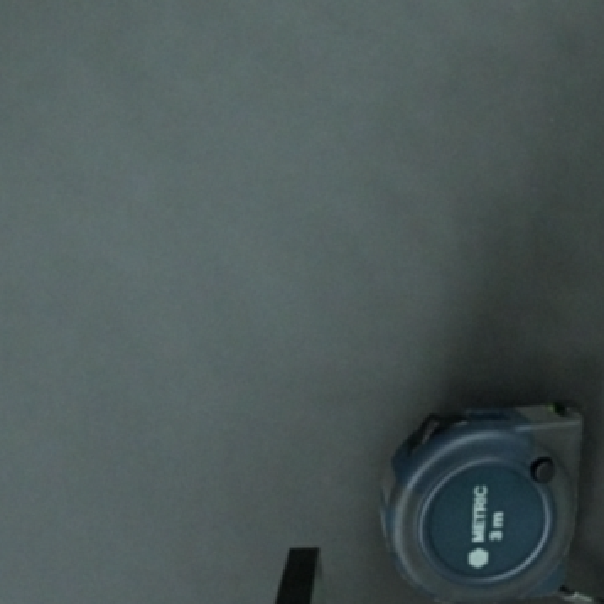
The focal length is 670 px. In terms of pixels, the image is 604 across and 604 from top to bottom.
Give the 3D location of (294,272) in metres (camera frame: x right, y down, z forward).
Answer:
(-0.002, -0.009, 0.216)

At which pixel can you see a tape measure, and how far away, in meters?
[501,491], 0.183 meters

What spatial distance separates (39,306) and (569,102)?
193mm

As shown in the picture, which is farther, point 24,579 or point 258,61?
point 24,579

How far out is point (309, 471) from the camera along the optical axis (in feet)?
0.72

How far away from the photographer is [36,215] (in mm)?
223

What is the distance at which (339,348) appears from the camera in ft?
0.71

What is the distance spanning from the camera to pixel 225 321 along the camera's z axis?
219mm

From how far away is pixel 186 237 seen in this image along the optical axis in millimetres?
218

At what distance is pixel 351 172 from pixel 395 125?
21 mm

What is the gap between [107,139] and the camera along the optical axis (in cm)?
21.9

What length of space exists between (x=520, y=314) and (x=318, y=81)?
10.1cm

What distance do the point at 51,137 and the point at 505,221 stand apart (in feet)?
0.52

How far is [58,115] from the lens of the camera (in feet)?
0.72

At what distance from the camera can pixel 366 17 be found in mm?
207

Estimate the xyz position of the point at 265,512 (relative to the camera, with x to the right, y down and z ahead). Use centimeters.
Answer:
(-1.3, 7.2, 22.3)
